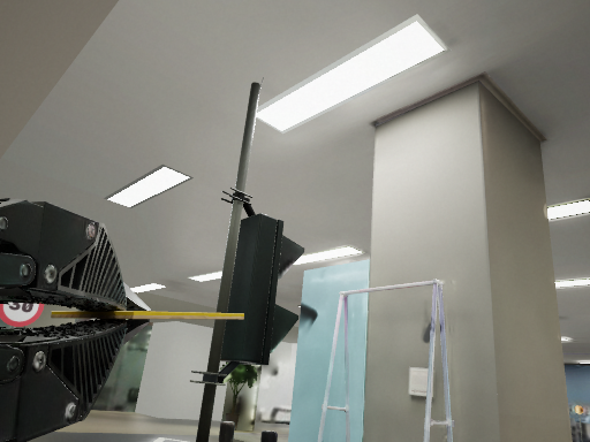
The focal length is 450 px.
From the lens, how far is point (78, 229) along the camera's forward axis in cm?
14.4

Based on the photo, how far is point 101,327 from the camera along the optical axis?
0.169m

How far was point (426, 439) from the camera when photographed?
165.6 cm

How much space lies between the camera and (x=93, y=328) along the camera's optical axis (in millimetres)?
168

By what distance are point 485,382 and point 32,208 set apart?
207.1 cm

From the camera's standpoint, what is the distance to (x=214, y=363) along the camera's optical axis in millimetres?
2006

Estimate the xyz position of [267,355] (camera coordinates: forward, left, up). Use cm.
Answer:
(210.1, 12.6, -62.3)

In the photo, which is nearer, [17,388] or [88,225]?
[17,388]

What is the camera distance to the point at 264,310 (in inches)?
84.40

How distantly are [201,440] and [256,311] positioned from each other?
1.910ft

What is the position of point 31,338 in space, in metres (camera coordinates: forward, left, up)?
(0.131, 0.076, -0.034)

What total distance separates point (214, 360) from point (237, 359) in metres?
0.102

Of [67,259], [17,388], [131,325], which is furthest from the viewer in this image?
[131,325]

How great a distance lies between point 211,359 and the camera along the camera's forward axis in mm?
2011

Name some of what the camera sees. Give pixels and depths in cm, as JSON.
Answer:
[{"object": "rack", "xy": [448, 421], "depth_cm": 177.9}]

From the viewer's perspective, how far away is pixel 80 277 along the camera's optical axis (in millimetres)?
145

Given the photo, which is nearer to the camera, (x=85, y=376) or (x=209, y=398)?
(x=85, y=376)

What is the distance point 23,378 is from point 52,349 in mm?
13
